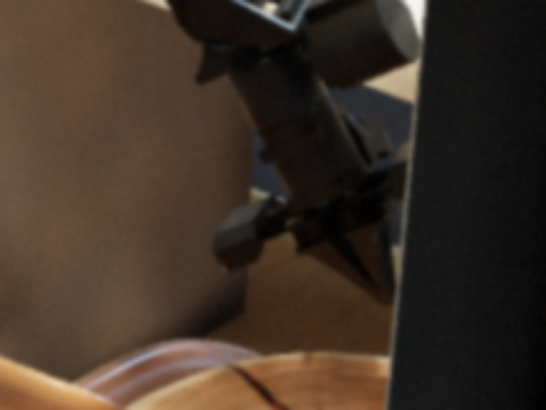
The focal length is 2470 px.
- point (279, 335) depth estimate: 2.91 m
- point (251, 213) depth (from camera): 1.75 m
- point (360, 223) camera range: 1.71 m
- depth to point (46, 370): 2.67 m
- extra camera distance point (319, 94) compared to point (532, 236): 0.92 m
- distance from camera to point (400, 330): 0.74 m
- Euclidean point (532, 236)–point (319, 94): 0.92 m
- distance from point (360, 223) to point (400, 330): 0.98 m
